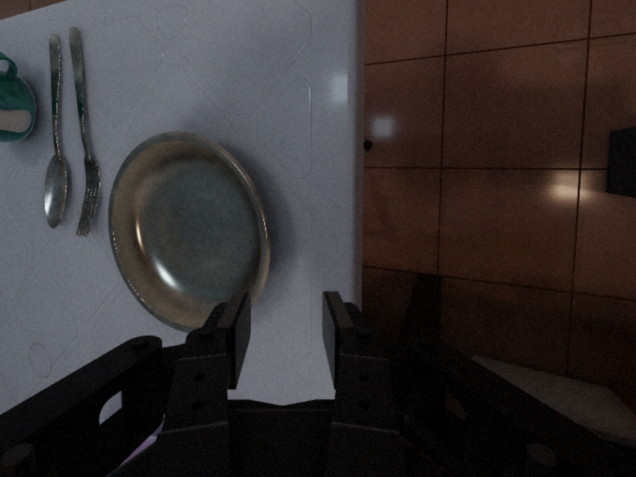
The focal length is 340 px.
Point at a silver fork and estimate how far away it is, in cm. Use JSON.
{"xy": [90, 198], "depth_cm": 35.4}
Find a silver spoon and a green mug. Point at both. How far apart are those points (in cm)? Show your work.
Silver spoon: at (59, 184), depth ≈ 37.7 cm
Green mug: at (3, 110), depth ≈ 34.4 cm
Offset in the image plane ≈ 8.3 cm
Depth offset = 37.7 - 34.4 = 3.3 cm
Straight-line distance = sqrt(offset in the image plane^2 + depth offset^2) = sqrt(8.3^2 + 3.3^2) = 8.9 cm
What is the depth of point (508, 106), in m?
0.84
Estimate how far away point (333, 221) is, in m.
0.25
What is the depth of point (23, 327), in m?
0.44
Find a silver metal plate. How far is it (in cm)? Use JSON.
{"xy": [210, 237], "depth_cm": 29.8}
